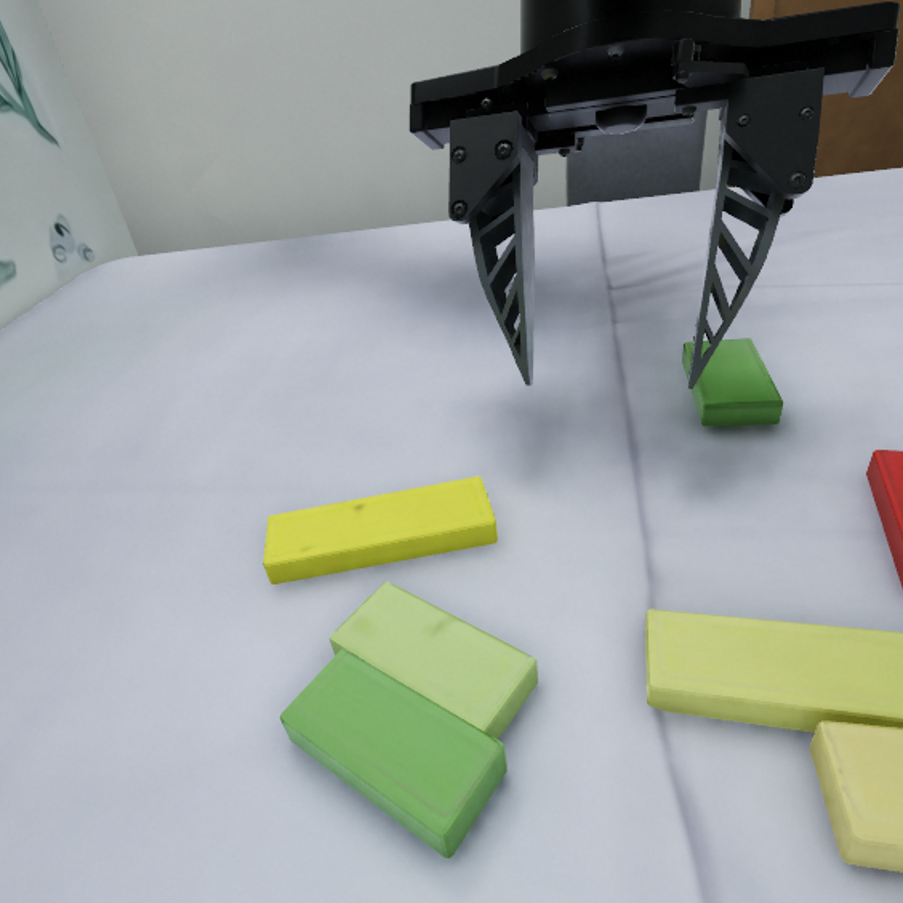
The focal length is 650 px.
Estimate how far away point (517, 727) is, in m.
0.191
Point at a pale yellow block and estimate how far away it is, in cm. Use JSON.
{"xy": [876, 772], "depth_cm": 15.3}
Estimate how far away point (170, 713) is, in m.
0.216
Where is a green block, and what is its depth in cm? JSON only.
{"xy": [449, 778], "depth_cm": 16.9}
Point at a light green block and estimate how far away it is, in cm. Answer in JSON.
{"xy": [445, 655], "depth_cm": 20.1}
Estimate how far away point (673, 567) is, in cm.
22.9
